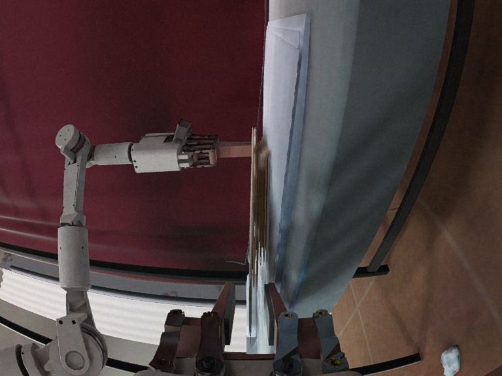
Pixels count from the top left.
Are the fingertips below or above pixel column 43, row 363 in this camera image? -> above
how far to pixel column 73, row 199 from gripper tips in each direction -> left by 11 in, up by 3 in, forward by 7 in
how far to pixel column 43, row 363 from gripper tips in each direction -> left by 11 in, down by 6 in, forward by 1 in
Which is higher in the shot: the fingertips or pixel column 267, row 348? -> the fingertips
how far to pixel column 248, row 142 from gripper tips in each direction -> left by 0 in, up by 7 in, forward by 10 in
